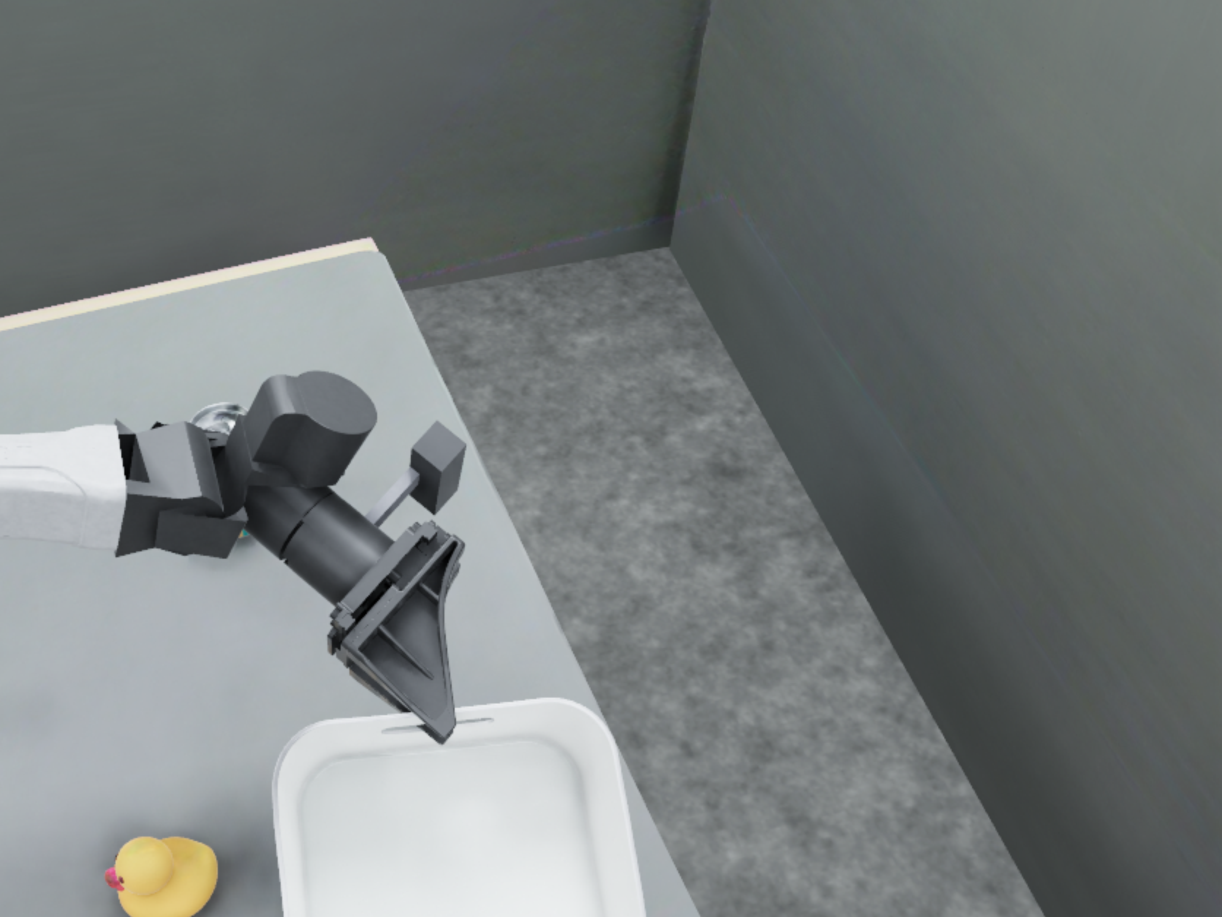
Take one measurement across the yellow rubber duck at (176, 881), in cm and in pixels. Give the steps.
Real size ~ 7.7 cm
Edges: (105, 881), (215, 881)
Apparent size = 215 - 105 = 110 px
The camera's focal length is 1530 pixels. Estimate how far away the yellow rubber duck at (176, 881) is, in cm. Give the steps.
Distance = focal length * real size / apparent size = 1530 * 7.7 / 110 = 107.1 cm
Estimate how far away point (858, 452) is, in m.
2.217
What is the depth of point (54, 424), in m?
1.437
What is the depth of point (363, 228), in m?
2.636
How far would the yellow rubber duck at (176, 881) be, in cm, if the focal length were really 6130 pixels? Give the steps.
Distance = focal length * real size / apparent size = 6130 * 7.7 / 110 = 429.1 cm
